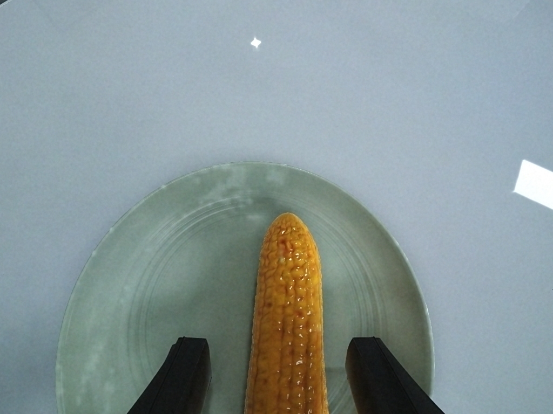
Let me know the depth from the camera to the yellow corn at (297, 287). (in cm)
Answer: 10.6 centimetres.
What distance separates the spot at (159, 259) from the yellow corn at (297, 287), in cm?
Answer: 9.9 centimetres.
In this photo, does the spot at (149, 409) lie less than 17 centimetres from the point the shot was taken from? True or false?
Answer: True.
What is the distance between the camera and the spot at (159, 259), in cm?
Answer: 14.8 centimetres.
